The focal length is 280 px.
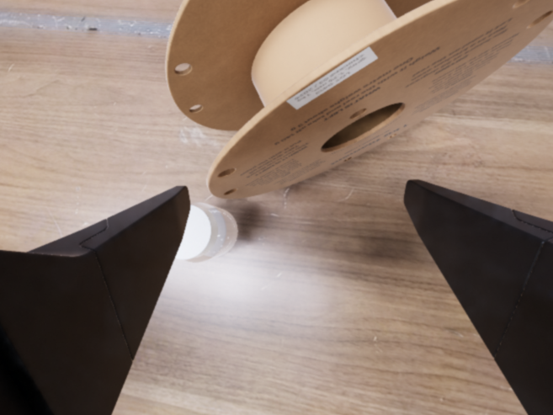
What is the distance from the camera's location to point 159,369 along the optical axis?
0.262 meters

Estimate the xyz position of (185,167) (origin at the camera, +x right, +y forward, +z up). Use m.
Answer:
(-0.093, 0.274, 0.044)

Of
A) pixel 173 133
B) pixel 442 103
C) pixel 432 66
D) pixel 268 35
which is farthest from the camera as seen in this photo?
pixel 173 133

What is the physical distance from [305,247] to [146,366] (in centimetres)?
17.2

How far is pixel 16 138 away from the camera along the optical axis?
0.929 ft

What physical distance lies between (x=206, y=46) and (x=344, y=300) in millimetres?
226

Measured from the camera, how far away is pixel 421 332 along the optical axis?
256mm

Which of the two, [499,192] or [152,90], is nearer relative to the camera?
[499,192]

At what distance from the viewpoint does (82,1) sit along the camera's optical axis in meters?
0.294

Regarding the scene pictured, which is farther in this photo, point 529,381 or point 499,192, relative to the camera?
point 499,192

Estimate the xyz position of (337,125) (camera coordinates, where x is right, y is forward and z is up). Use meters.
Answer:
(0.031, 0.137, 0.043)

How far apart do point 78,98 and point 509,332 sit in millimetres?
378

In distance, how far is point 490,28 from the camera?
0.099 metres

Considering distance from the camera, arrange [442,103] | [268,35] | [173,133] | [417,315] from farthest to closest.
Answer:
[173,133]
[417,315]
[442,103]
[268,35]

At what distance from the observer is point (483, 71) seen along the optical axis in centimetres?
16.2

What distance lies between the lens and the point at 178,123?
0.277 metres

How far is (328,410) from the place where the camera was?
0.835 feet

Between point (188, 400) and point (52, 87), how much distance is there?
1.133 feet

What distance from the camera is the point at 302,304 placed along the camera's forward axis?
0.856 ft

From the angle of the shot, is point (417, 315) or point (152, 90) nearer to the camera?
point (417, 315)

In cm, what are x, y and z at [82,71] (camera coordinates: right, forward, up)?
(-22.1, 28.6, 15.7)

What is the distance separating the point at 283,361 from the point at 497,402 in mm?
169

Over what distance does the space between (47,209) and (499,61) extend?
39.1cm
